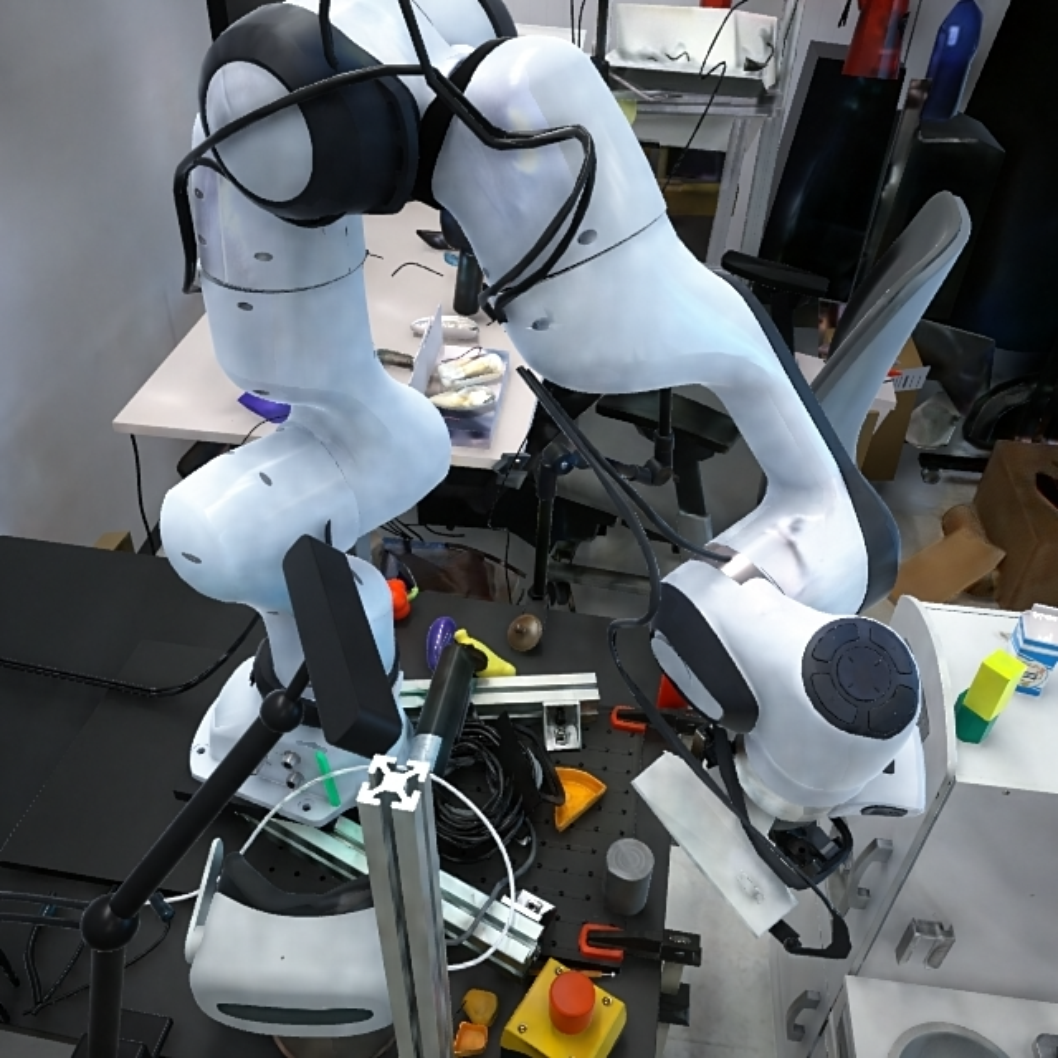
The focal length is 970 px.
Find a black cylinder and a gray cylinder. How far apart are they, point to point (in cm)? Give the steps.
Black cylinder: pixel (448, 703), depth ≈ 100.7 cm
Gray cylinder: pixel (622, 867), depth ≈ 88.3 cm
Difference in the image plane ≈ 21.0 cm
Depth difference = 100.7 − 88.3 = 12.4 cm
Distance = √(difference in the image plane² + depth difference²) = √(21.0² + 12.4²) = 24.4 cm
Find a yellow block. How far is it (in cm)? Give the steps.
Pixel: (996, 681)
Edge pixels: (978, 714), (1009, 654)
Apparent span = √((1009 − 978)² + (714 − 654)²) = 68 px
Actual span ≈ 6.6 cm
Depth = focal length × actual span / apparent span = 970 × 6.6 / 68 = 94.1 cm
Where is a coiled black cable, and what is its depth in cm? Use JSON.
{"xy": [513, 829], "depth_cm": 93.9}
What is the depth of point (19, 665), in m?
1.12
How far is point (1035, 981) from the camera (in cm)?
112.3
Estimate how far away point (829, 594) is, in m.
0.61
